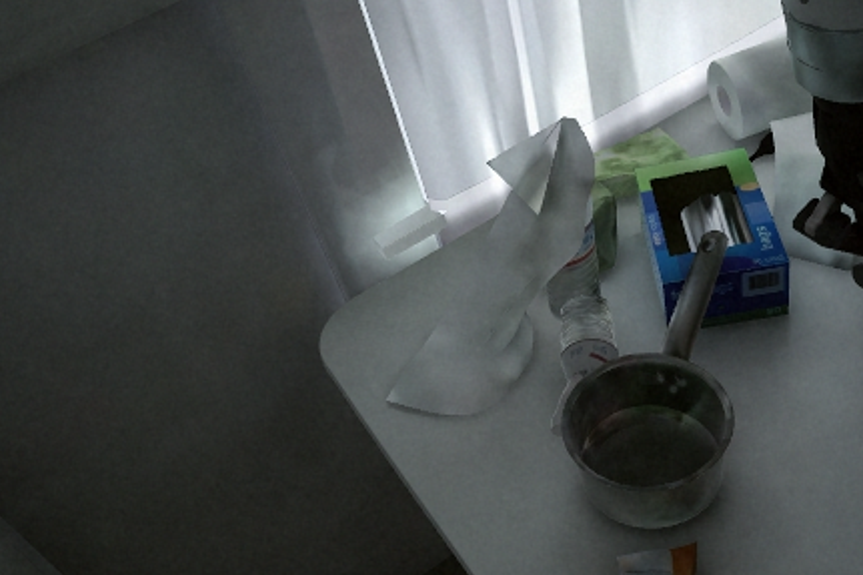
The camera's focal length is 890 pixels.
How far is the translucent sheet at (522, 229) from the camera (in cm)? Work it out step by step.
Physical span: about 33.8 cm
Edges: (444, 414), (570, 118)
Apparent span = sqrt((570 - 444)^2 + (414 - 118)^2) = 322 px
Depth = focal length * physical span / apparent span = 890 * 33.8 / 322 = 93.4 cm
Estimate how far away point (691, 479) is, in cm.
73.3
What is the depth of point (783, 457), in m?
0.821
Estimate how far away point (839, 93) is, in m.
0.469
